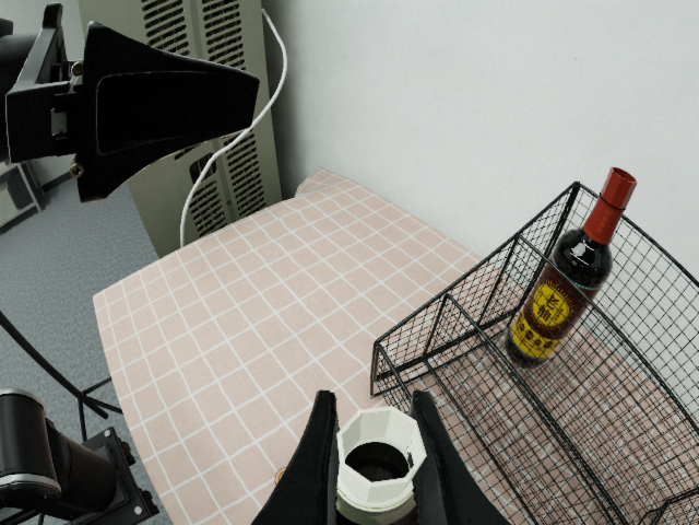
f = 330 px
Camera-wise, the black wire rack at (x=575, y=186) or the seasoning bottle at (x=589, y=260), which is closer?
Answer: seasoning bottle
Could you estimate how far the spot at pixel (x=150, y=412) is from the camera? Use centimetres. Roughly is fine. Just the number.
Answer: 32
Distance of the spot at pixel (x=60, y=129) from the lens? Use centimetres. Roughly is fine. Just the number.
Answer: 6
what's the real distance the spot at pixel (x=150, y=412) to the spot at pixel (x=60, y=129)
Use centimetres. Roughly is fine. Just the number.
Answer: 38
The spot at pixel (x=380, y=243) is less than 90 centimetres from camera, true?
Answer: Yes
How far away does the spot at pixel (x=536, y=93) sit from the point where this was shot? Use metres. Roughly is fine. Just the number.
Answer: 0.33
